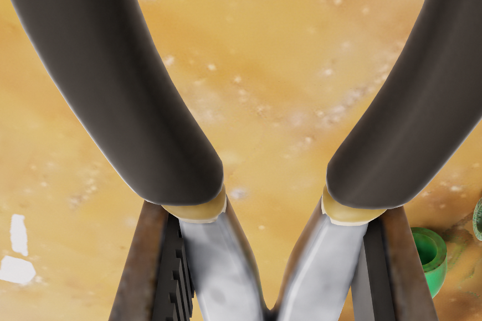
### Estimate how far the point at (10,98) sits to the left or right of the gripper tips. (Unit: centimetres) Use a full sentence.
Compared with the fingertips, the point at (10,98) sits off to the side by 10.5 cm left.

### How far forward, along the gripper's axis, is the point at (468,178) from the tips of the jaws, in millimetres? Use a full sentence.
Projected onto the approach axis, the distance from the fingertips to the point at (468,178) comes to 122 mm.

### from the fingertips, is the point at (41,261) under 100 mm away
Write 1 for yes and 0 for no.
0

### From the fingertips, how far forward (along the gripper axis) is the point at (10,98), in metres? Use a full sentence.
The remaining forward travel before the fingers are even with the point at (10,98) is 0.125 m.

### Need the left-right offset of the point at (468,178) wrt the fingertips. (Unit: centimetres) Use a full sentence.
The lateral move that lines the hand up with the point at (468,178) is 8.7 cm right.

